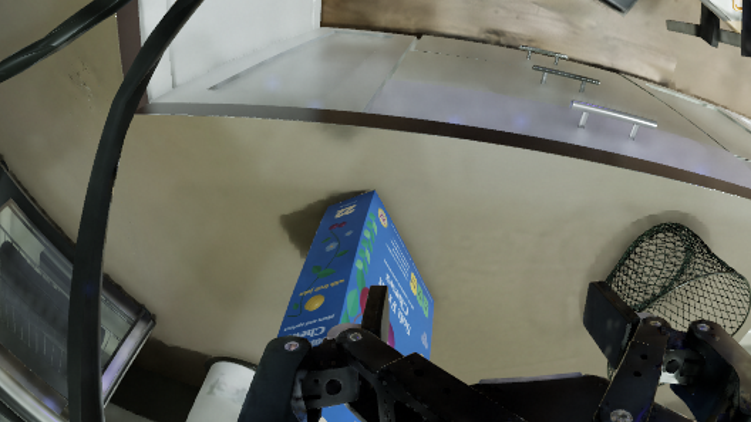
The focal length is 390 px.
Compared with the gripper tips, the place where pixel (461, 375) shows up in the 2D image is lower.
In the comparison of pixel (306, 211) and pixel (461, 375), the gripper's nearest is pixel (306, 211).
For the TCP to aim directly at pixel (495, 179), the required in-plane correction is 45 mm right and 17 mm up.
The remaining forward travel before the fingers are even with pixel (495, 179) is 213 mm.
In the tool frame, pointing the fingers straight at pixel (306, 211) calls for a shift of 152 mm left and 20 mm down.
